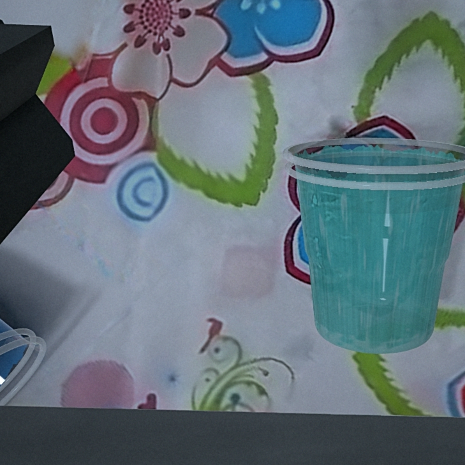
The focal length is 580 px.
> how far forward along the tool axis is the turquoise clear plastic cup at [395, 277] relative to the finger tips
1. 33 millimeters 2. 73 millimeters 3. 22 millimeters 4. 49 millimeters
2.
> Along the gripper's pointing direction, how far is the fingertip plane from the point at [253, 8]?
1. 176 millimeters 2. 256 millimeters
1.
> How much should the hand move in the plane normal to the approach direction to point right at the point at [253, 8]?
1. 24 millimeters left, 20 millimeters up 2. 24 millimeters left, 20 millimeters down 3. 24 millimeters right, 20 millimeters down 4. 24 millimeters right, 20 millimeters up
2.
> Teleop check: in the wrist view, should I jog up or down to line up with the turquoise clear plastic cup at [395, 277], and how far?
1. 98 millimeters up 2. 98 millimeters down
2.
